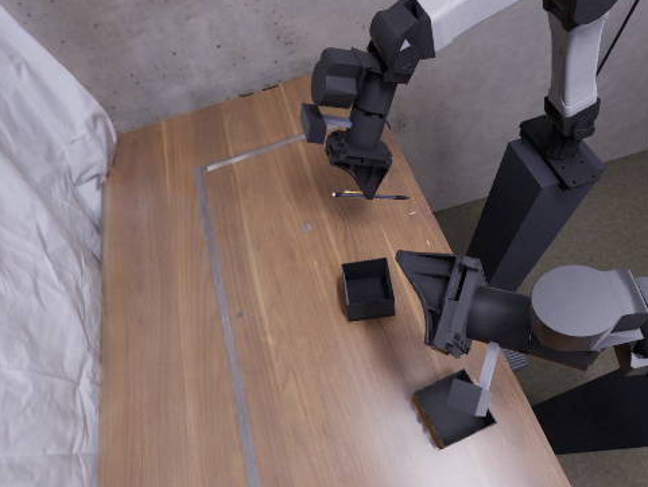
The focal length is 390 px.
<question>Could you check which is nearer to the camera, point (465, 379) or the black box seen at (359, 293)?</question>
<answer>point (465, 379)</answer>
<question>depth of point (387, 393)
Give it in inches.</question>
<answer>about 25.5in</answer>
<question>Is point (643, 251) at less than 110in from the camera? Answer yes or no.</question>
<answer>yes</answer>
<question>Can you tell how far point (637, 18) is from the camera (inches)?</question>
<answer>about 49.4in</answer>
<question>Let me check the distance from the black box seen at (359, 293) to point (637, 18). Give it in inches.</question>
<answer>about 50.8in</answer>
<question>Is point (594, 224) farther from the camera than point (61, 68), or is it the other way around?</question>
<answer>point (594, 224)</answer>
